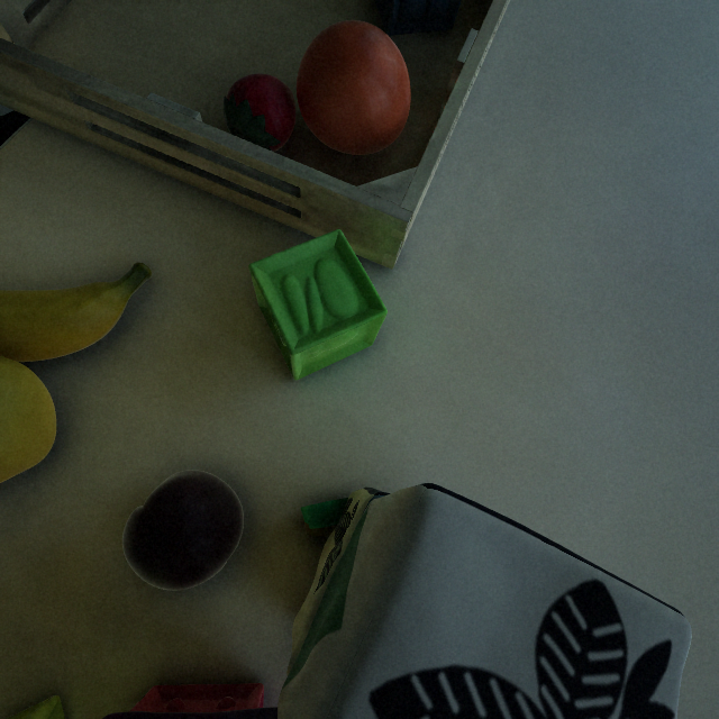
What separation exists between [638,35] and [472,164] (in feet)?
0.70

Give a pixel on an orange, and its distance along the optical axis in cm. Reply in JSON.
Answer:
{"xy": [339, 92], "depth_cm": 26.1}

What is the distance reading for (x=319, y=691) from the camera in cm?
10.2

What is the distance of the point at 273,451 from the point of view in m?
0.27

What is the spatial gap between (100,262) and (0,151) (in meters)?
0.11

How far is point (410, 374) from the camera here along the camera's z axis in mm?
286

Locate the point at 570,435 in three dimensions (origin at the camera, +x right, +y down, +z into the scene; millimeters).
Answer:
(130, 47, 286)

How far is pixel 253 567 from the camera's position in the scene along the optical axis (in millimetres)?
246

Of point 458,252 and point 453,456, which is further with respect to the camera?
point 458,252

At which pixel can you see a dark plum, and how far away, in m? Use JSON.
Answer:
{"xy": [201, 512], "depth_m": 0.205}

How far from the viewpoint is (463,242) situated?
318 millimetres

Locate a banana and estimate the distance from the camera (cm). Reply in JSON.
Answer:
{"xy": [81, 324], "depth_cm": 24.5}

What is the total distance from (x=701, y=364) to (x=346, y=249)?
0.827 ft

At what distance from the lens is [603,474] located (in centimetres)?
28.1

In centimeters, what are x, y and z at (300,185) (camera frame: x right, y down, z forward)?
(-3.3, -9.8, 26.1)

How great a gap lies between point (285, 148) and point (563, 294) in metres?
0.21

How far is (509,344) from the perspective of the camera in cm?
29.9

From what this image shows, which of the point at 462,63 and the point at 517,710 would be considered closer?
the point at 517,710

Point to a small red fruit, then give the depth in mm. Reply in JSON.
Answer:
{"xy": [266, 118], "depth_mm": 282}

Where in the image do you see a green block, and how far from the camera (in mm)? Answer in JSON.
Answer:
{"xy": [333, 296], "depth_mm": 237}

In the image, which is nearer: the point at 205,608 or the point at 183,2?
the point at 205,608

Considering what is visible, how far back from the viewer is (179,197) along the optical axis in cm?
30.5
